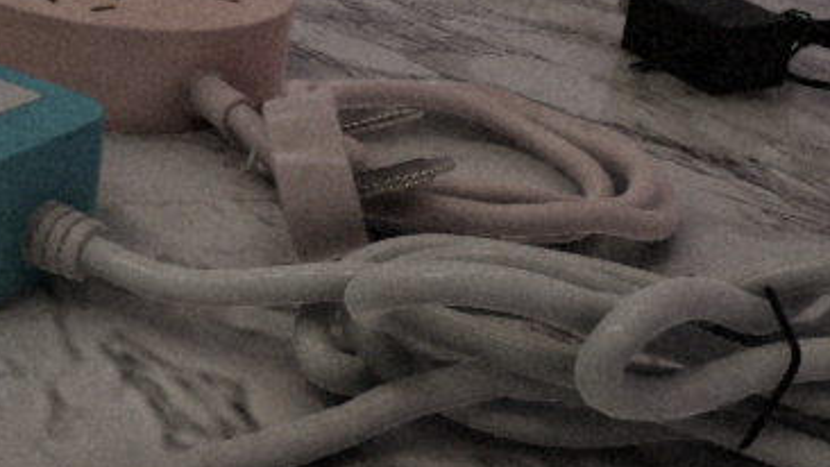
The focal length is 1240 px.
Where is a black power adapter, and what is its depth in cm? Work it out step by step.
Position in the image: (706, 21)
Edges: (619, 1), (786, 73)
Apparent size = √((786 - 619)² + (73 - 1)²) = 182 px
Physical size ≈ 6.8 cm
Depth = focal length · physical size / apparent size = 1240 · 6.8 / 182 = 46.3 cm
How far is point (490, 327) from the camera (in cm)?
21.2
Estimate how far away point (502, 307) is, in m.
0.192
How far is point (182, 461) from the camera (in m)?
0.188
